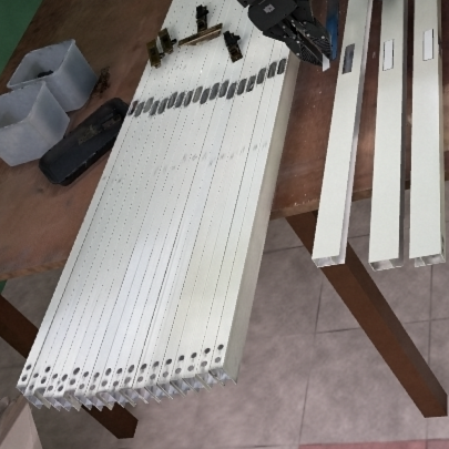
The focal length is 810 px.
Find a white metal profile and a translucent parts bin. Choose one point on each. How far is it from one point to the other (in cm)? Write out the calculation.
White metal profile: at (347, 93), depth ≈ 132.4 cm
Translucent parts bin: at (39, 100), depth ≈ 169.2 cm
Gap across the image ≈ 57.5 cm
Depth gap = 169.2 − 132.4 = 36.8 cm
Distance = √(gap across the image² + depth gap²) = √(57.5² + 36.8²) = 68.3 cm
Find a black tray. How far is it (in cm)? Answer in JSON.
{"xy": [65, 156], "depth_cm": 167.9}
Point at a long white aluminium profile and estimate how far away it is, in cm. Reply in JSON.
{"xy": [124, 262], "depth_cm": 127.5}
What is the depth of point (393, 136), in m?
1.197
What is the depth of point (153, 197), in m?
1.356
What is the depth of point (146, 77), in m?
1.659
